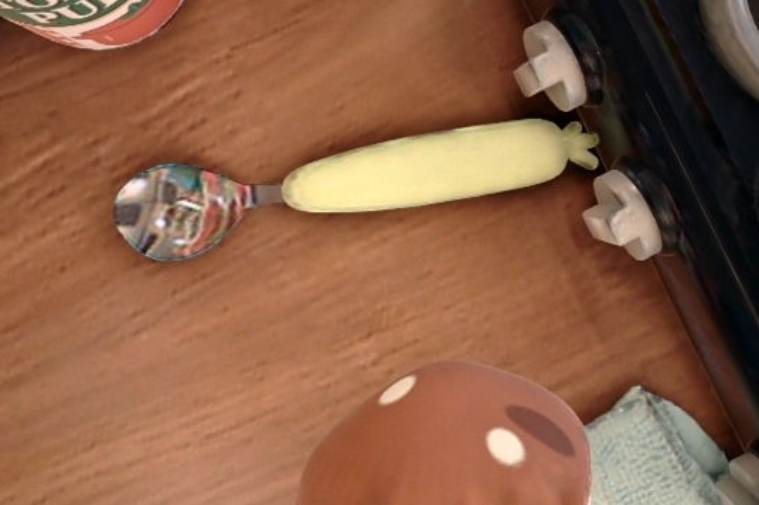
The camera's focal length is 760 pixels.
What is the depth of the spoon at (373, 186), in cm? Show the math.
Physical span: about 14.9 cm
Edges: (113, 219), (597, 158)
Span in pixels = sqrt((597 - 113)^2 + (219 - 158)^2) = 488 px
Depth = focal length * physical span / span in pixels = 760 * 14.9 / 488 = 23.2 cm
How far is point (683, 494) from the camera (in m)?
0.23
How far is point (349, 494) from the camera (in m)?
0.11
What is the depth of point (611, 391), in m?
0.24
